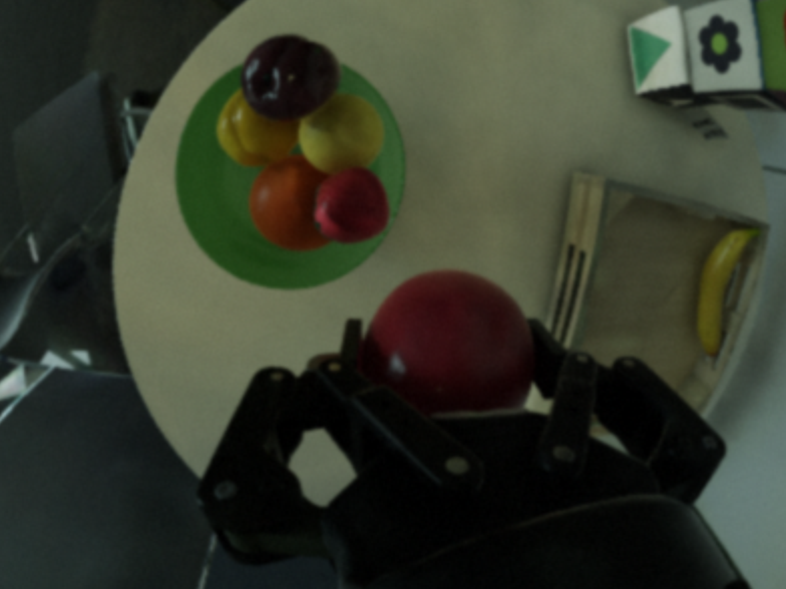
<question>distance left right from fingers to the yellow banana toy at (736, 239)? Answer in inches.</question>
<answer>Right by 14.8 in.</answer>
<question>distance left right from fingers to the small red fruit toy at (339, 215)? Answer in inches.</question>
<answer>Left by 2.1 in.</answer>
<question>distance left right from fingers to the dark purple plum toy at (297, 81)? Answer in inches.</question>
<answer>Left by 2.7 in.</answer>
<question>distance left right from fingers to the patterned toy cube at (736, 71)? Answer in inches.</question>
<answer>Right by 8.9 in.</answer>
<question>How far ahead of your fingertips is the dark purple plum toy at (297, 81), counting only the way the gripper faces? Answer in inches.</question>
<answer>0.8 in.</answer>
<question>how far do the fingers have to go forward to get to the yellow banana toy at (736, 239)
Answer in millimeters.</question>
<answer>121 mm.</answer>
